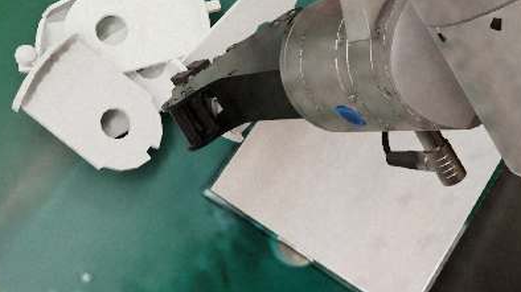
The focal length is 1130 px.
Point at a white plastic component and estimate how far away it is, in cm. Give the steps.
Pixel: (54, 81)
Opposite edges: (15, 50), (153, 147)
Size in pixels = sqrt((153 - 15)^2 + (147 - 50)^2) = 169 px
Real size ≈ 9.8 cm
Depth = focal length * real size / size in pixels = 1130 * 9.8 / 169 = 65.5 cm
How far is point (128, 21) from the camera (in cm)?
68.1
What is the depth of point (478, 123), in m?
0.403
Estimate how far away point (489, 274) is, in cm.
111.5
